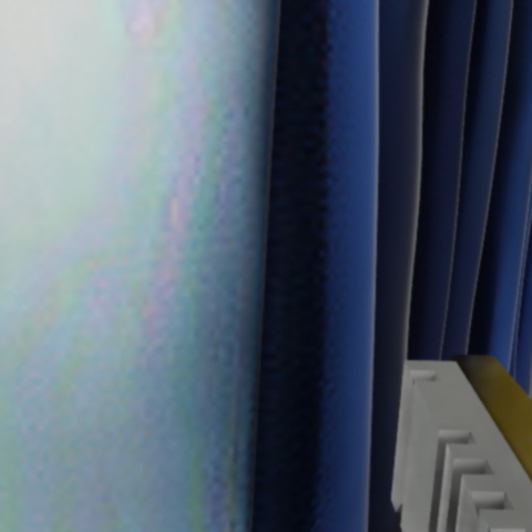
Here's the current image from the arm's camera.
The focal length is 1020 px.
Q1. What's the planar correction from the current tool axis to the surface at (x=24, y=436)?
A. 0.8 in right, then 1.0 in down
B. 0.8 in left, then 1.0 in up
C. 0.8 in left, then 1.0 in down
D. 0.8 in right, then 1.0 in up
A1. C. 0.8 in left, then 1.0 in down

Q2. The blue folded jeans @ (x=310, y=416) within 6 in of the fingers' ends?
A. No
B. Yes
A2. B. Yes

Q3. How far should the hand move laterally to line up with the surface at (x=304, y=370) (inches)?
A3. 0.6 in right

Q4. The surface at (x=396, y=276), left or right of the fingertips, and how much?
A. 1.5 in left
B. 1.5 in right
A4. B. 1.5 in right

Q5. Approach-axis distance from fingertips to the surface at (x=396, y=276), please.
A. 2.3 in
B. 4.0 in
C. 6.9 in
A5. B. 4.0 in

Q6. How far forward must the end effector still travel before its fingertips draw level with the surface at (x=304, y=370)?
A. 1.0 in
B. 1.5 in
C. 3.7 in
D. 2.4 in
A6. D. 2.4 in

